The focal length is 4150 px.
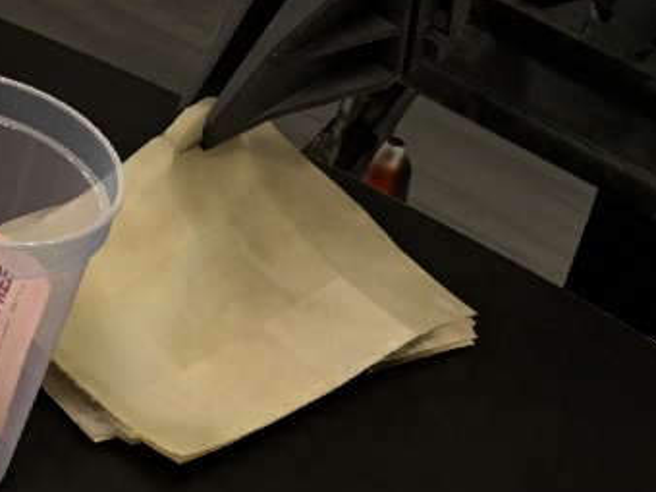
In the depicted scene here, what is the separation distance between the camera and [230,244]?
1408 millimetres

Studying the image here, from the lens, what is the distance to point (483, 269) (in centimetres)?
147.6

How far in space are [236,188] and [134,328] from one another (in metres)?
0.078

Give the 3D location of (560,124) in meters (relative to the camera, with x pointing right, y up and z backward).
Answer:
(0.091, 0.048, -1.626)

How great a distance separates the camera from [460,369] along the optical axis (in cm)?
142.1

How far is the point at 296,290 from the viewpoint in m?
1.411

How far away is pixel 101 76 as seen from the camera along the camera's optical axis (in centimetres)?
151.4

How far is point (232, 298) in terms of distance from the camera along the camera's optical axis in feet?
4.576

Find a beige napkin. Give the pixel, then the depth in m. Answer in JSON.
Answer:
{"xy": [218, 267], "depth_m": 1.400}

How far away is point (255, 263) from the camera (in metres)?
1.409

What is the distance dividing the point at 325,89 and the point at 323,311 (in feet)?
0.265

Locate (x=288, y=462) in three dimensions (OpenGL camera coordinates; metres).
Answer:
(-0.013, -0.070, -1.352)

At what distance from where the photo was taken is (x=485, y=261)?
58.29 inches
